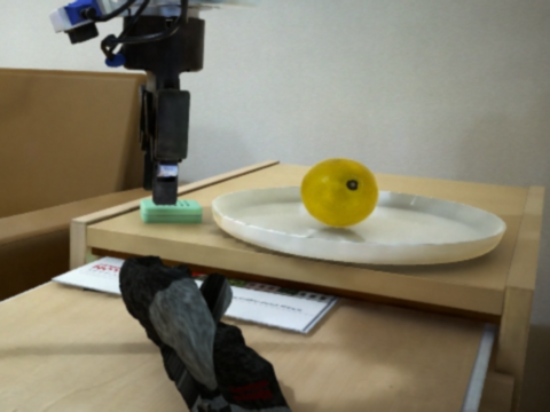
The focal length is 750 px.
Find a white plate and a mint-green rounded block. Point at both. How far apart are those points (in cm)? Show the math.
White plate: pixel (434, 221), depth ~ 72.7 cm
Mint-green rounded block: pixel (165, 214), depth ~ 70.1 cm
Gap in the image plane ~ 26.2 cm
Depth gap = 72.7 - 70.1 = 2.6 cm
Straight-line distance = sqrt(gap in the image plane**2 + depth gap**2) = sqrt(26.2**2 + 2.6**2) = 26.3 cm
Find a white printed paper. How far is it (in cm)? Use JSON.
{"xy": [296, 308], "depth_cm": 56.9}
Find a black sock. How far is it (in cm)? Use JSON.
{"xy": [203, 340], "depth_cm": 37.2}
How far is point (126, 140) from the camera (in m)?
1.14
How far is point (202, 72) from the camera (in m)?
1.40
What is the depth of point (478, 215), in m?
0.71
